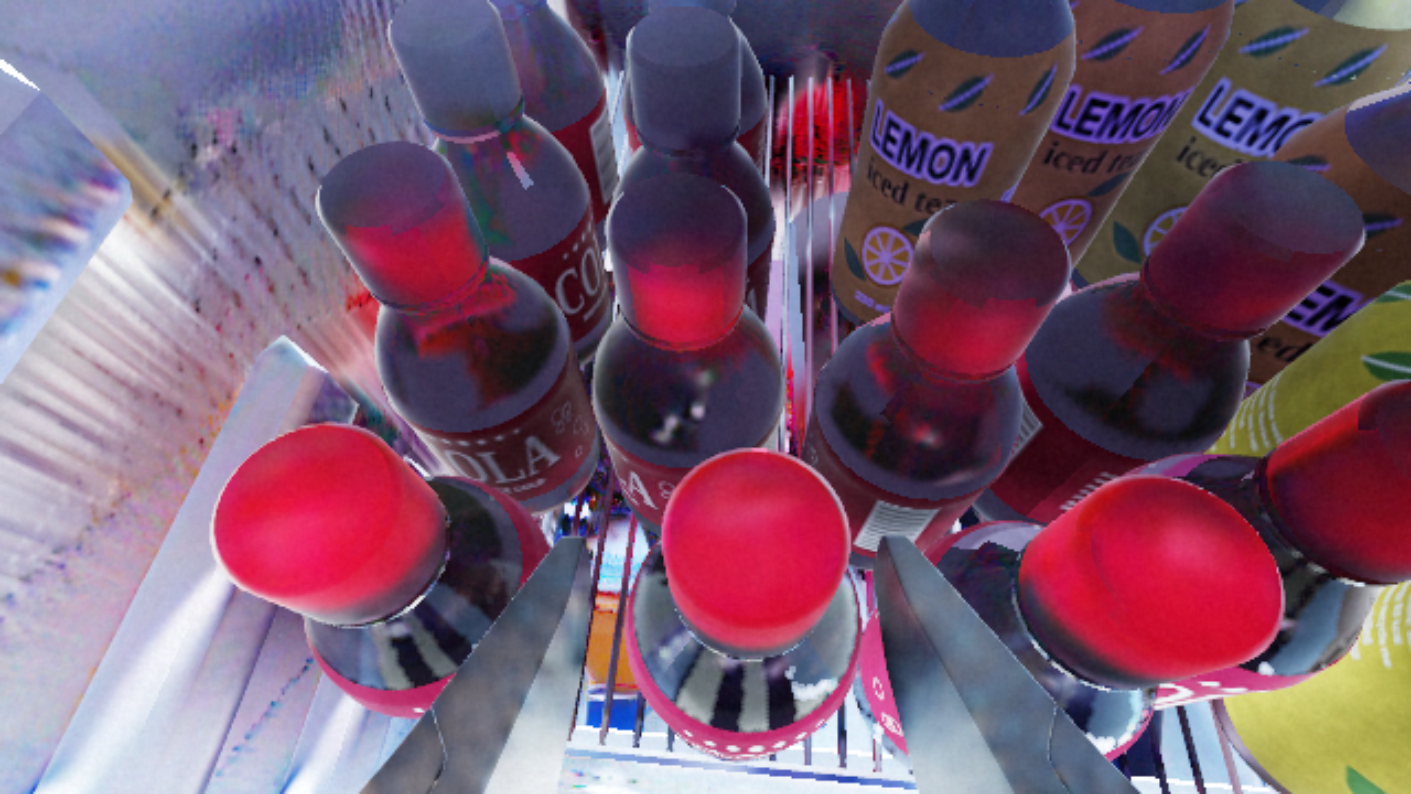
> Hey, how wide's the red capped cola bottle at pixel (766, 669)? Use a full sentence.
The real width of the red capped cola bottle at pixel (766, 669) is roughly 4.6cm.
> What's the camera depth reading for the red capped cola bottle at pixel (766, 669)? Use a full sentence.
The scene depth at the red capped cola bottle at pixel (766, 669) is 11.6cm.
